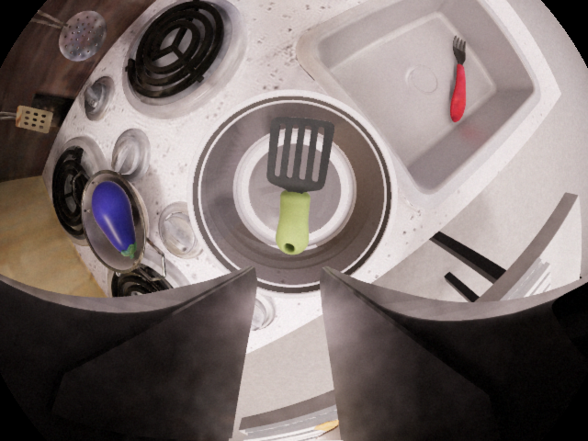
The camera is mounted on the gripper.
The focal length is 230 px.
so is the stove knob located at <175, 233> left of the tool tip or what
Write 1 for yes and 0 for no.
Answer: 1
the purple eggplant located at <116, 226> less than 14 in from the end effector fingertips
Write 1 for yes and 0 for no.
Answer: 1
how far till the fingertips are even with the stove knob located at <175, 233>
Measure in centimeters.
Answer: 6.6 cm
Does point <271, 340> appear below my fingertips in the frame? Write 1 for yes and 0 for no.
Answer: 1
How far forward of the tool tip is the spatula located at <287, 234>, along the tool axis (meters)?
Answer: 0.042 m
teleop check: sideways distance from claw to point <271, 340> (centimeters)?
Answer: left by 2.1 cm
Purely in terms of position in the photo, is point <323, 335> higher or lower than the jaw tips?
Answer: lower
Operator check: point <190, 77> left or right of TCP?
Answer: left
